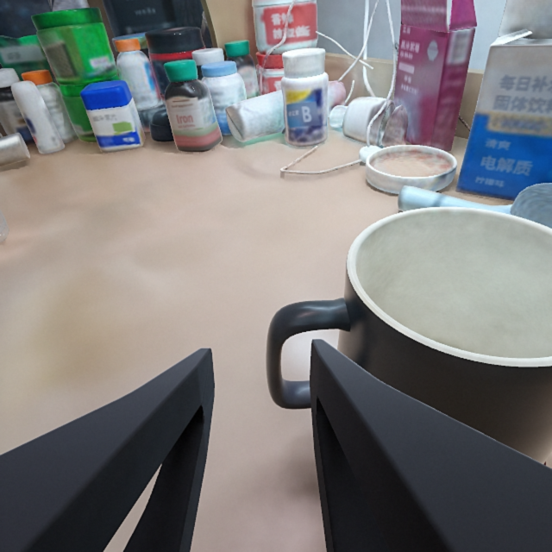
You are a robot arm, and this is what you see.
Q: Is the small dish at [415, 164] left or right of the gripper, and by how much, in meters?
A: Right: 0.161 m.
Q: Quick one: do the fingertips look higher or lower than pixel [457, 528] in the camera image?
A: Higher.
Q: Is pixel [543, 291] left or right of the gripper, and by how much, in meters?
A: Right: 0.115 m.
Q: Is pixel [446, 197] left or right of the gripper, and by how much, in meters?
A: Right: 0.156 m.
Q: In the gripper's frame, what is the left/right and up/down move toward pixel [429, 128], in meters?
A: Right: 0.187 m, then up: 0.043 m.
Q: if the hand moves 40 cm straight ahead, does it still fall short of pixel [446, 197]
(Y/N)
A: N.
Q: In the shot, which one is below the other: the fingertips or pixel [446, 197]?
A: The fingertips.
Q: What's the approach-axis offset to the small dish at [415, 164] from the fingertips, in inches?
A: 14.0 in.
